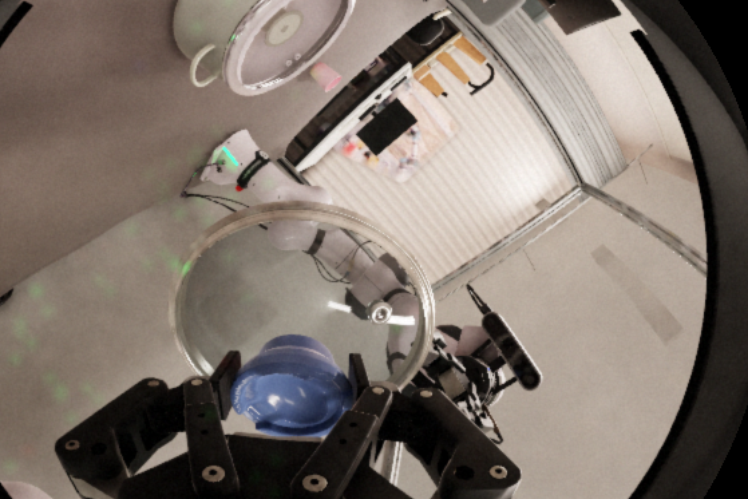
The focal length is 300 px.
Input: tcp to the cooking pot at x=206, y=31 along the approach axis, how far
I need it in metres. Just the number.
Output: 0.154
Input: What two moves in the plane at right angles to the fingers would put the TCP in line with the cooking pot at x=206, y=31, in metres?
Output: left: 0.127, then up: 0.325
